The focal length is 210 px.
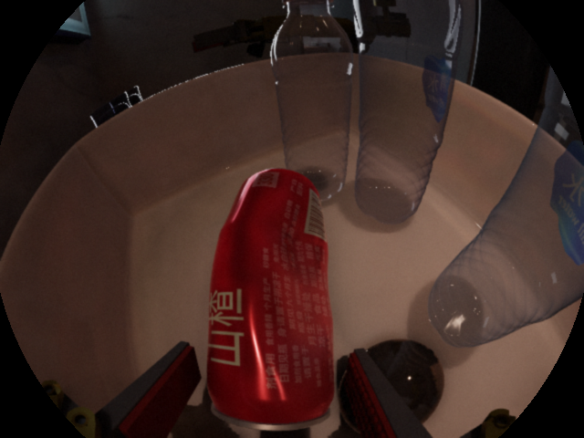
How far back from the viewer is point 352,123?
266 millimetres

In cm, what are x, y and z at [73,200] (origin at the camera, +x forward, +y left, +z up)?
(11.0, 19.4, 1.7)

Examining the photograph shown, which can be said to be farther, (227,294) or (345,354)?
(345,354)

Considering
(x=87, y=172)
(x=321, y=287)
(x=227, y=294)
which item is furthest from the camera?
(x=87, y=172)

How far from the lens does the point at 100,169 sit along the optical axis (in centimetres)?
16.0

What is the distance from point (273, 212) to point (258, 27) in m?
0.334

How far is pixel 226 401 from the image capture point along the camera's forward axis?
0.054 metres

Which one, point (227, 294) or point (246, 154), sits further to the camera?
point (246, 154)

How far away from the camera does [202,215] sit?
190 millimetres

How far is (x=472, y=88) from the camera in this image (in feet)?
0.353

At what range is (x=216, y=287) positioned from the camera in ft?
0.279

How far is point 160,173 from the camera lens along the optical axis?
0.202 metres

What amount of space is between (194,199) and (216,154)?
0.193 feet

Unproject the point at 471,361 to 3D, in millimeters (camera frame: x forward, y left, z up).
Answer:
(80, -125, -99)

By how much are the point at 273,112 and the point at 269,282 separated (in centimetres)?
20.9

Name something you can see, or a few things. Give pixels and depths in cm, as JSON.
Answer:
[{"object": "short clear bottle", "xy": [302, 58], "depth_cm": 9.1}, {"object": "clear water bottle", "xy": [426, 46], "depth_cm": 5.4}, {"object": "drink can", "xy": [278, 391], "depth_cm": 5.6}]

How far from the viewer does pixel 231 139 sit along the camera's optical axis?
0.726ft

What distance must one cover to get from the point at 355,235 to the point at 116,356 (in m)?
0.209
